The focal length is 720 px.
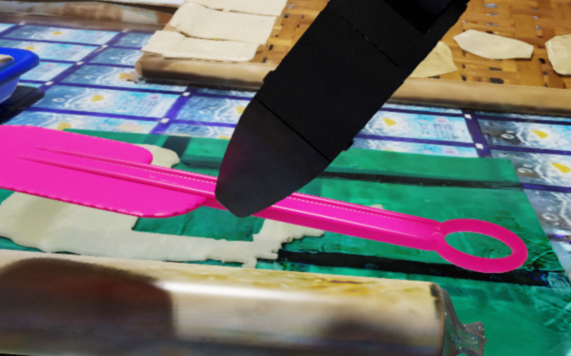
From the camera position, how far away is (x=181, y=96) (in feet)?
2.193

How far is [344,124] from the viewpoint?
0.183 metres

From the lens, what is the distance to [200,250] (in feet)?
1.281

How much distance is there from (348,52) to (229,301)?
138 mm

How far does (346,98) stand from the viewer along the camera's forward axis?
7.11 inches

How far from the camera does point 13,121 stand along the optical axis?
0.581 m

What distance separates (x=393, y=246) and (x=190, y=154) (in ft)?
0.610

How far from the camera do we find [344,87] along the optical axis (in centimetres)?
18.0

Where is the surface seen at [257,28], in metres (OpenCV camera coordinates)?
(-0.029, -0.158, 0.767)

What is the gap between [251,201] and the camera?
21.7cm

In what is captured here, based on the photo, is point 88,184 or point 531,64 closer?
point 88,184

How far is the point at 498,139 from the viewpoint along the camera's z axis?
600 mm

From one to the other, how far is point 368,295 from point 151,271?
88 millimetres

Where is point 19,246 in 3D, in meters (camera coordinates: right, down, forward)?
(-0.143, 0.037, 0.394)

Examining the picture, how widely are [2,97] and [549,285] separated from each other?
1.498 ft

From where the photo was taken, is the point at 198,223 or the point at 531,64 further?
the point at 531,64

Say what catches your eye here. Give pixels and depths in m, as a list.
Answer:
- rolling pin (20,291): 0.287 m
- pink plastic spatula (165,193): 0.236 m

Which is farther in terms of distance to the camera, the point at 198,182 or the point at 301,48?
the point at 198,182
